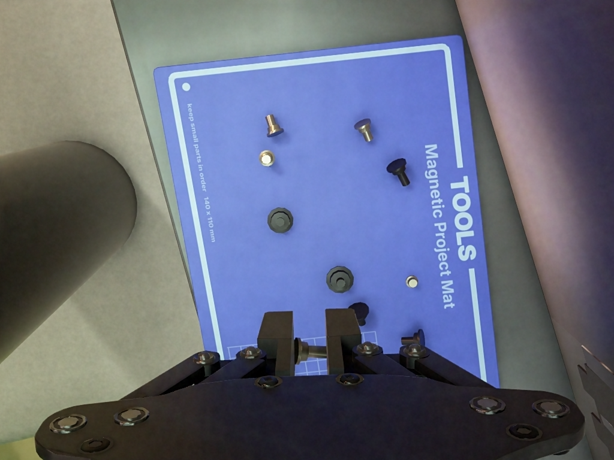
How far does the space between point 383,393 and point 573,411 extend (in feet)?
0.104

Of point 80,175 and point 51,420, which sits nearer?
point 51,420

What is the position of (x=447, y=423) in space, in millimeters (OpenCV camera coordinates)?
(23, 31, 119)

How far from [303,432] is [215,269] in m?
0.169

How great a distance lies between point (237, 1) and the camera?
266mm

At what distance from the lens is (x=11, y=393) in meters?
0.789

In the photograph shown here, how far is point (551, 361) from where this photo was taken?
0.969ft

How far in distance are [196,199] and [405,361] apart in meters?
0.141

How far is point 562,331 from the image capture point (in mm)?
280

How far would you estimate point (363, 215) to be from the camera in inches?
11.02

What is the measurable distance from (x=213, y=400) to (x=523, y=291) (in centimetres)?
18.9

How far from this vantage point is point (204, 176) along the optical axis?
0.276 metres

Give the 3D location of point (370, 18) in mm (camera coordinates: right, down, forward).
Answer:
(23, -77, 268)

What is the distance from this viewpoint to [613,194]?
0.597 ft

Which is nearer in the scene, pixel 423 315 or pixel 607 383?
pixel 607 383

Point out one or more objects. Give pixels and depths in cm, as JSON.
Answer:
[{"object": "small screw", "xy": [308, 350], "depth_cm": 18.6}]

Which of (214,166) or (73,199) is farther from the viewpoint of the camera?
(73,199)

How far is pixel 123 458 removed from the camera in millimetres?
112
